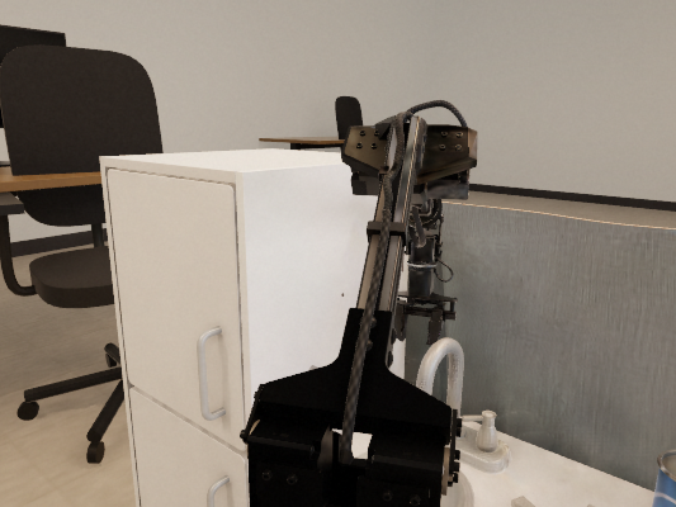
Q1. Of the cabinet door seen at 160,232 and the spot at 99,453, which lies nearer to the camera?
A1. The cabinet door seen at 160,232

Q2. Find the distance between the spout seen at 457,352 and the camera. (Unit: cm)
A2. 65.3 centimeters

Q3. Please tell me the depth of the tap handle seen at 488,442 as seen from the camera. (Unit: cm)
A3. 65.3 centimeters

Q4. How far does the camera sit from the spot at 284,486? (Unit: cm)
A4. 24.1 centimeters

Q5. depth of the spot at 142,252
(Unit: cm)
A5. 66.3 centimeters

